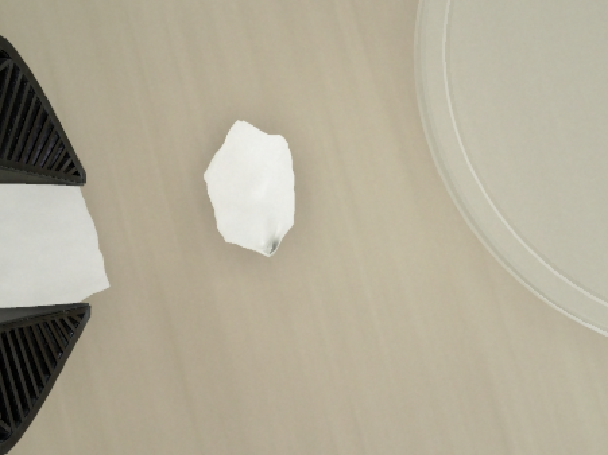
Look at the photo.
Query: Point (31,232) is how far from the camera? Reply in plain English.
Result: Close to 188 mm.
Query: How far from the camera would you say point (2,199) is? Reply in plain English.
Result: About 189 mm.
Query: Need the farther of point (10,447) and point (65,224) from the camera. Reply in plain English.
Result: Point (65,224) is more distant.
Query: is point (274,154) closer than 400 mm to the camera
(Y/N)
Result: Y
Query: I'm wondering how far point (38,255) is from point (2,199). Reply in plain English.
Result: That's roughly 15 mm.
Query: What's the z-distance of point (38,255) from the camera? Reply in plain English.
Result: I'd say 186 mm.
Query: what depth is point (286,201) at
Reply in plain English.
Result: About 211 mm from the camera.
Query: What is the Euclidean distance between point (65,224) and point (286,201)? Reply in plain English.
Result: Around 54 mm.
